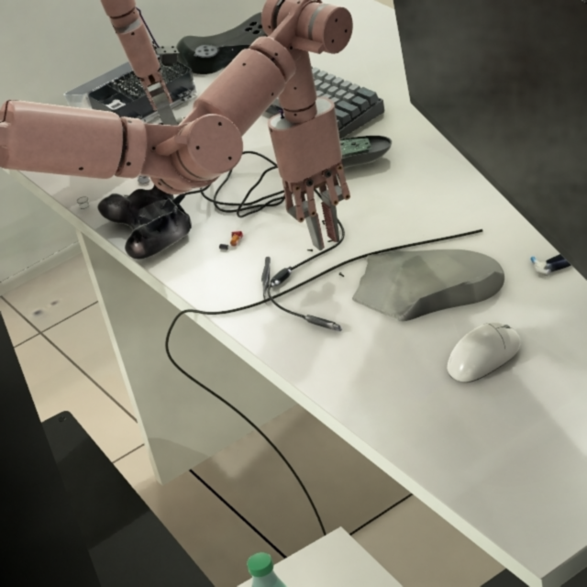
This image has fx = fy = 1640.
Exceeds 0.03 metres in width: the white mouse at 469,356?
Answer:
Yes
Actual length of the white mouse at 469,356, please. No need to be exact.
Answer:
0.1 metres
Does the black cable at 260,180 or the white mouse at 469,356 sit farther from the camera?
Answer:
The black cable
